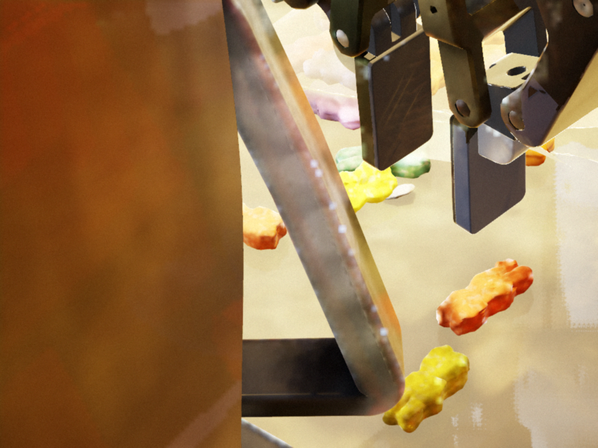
Does the surface at [126, 402] appear closer to the camera than the orange red gummy bear @ [491, 288] in this picture? (yes/no)
Yes.
What distance separates the orange red gummy bear @ [491, 288] from the yellow gummy bear @ [440, 380], in mm?
38 mm or so.
Which of the surface at [271, 436] and the surface at [2, 380] is at the front, depth-wise?
It looks like the surface at [2, 380] is nearer.
Of the two, the yellow gummy bear @ [440, 380] and the surface at [194, 430], which one is farther back?
Looks like the yellow gummy bear @ [440, 380].
What's the depth to the surface at [336, 352], in mm?
423 mm from the camera.
